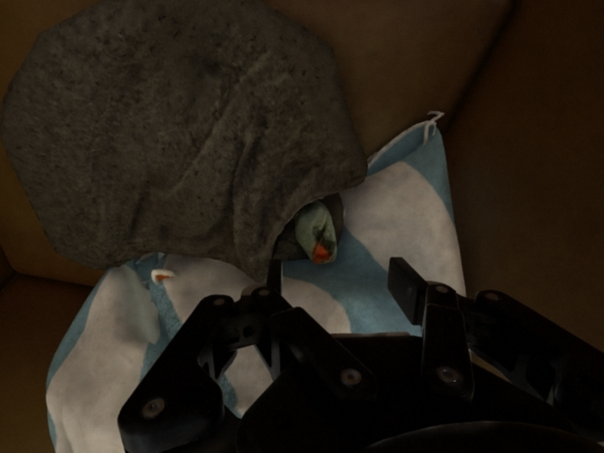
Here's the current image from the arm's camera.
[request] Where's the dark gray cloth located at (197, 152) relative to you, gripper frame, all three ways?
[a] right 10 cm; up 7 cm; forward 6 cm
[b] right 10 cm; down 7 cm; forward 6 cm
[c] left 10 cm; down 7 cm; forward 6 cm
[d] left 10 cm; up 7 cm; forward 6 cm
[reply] [d]
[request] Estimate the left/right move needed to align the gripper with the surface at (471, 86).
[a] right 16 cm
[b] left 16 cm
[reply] [a]
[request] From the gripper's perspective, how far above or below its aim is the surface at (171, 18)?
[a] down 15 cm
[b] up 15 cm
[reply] [b]
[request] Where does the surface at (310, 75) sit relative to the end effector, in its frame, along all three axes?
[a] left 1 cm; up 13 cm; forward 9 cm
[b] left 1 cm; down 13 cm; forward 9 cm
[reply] [a]
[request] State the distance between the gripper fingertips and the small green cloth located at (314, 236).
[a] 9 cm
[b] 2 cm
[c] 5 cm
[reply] [a]
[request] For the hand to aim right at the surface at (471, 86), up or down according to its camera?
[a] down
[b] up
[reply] [b]
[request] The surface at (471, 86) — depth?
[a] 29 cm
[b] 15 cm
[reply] [a]
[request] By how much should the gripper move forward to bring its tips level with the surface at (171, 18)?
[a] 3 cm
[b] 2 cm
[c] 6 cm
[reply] [c]
